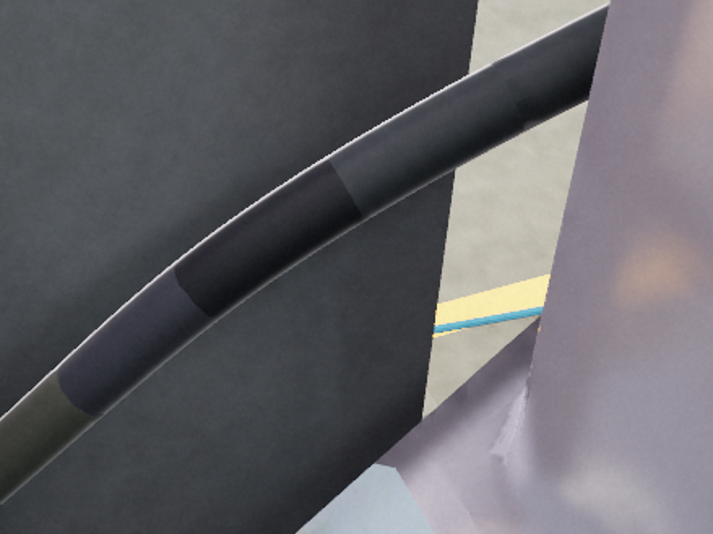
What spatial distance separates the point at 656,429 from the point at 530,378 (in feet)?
0.158

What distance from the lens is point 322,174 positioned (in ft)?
0.783

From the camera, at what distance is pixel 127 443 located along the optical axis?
0.344 m

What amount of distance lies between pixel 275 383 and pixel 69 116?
4.45 inches

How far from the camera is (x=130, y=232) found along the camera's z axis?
0.974 ft

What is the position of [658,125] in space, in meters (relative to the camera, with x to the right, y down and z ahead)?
(0.044, -0.020, 0.184)

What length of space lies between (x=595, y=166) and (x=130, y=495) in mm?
209

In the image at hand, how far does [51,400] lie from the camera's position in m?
0.253

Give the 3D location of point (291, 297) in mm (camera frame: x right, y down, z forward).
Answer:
(-18, 9, 330)

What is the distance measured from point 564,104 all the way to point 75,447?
0.579 ft

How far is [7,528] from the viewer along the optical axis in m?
0.349

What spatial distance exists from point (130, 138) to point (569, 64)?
103 millimetres

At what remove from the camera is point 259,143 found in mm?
294

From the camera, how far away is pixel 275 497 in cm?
38.3

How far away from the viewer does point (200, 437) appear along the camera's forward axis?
1.158ft

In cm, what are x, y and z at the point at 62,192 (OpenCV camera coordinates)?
(-7.1, -1.8, 28.2)

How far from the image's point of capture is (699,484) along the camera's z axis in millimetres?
194
